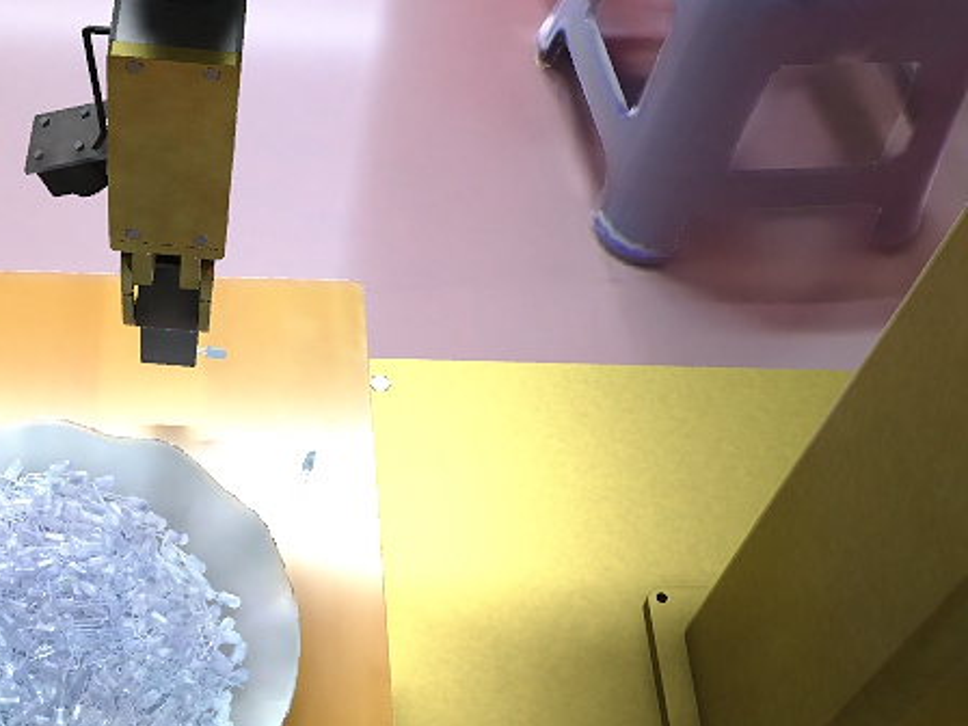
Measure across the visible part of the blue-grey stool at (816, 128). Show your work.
Real size ≈ 29.4 cm
Edges: (599, 128), (952, 128)
Apparent size = 952 - 599 = 353 px
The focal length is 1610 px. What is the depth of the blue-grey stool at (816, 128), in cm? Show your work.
Depth = focal length * real size / apparent size = 1610 * 29.4 / 353 = 134.1 cm
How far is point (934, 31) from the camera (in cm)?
127.6
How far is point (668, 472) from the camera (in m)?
0.973
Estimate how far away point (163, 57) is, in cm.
47.6
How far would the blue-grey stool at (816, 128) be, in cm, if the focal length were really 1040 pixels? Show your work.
Depth = focal length * real size / apparent size = 1040 * 29.4 / 353 = 86.6 cm
